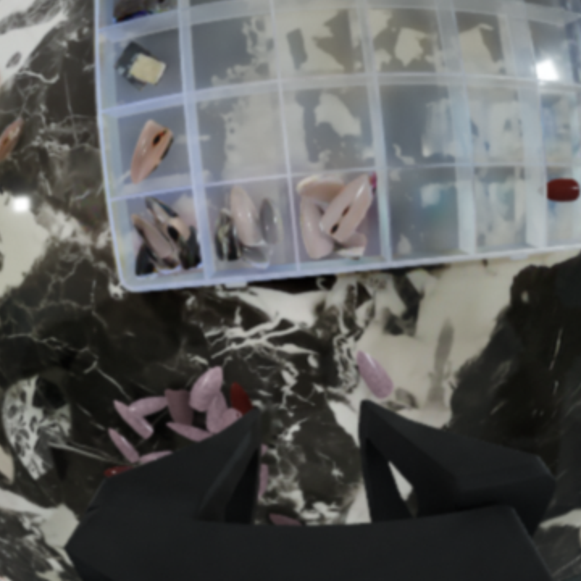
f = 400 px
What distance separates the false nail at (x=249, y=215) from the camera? 144 millimetres
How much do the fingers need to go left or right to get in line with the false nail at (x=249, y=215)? 22 millimetres left
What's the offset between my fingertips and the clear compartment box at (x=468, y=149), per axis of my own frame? 57 millimetres right, 92 millimetres up, 22 millimetres forward
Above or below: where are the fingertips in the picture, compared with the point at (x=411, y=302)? below
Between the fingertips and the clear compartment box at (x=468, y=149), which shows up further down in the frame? the fingertips
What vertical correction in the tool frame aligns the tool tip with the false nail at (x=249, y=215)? 66 millimetres up
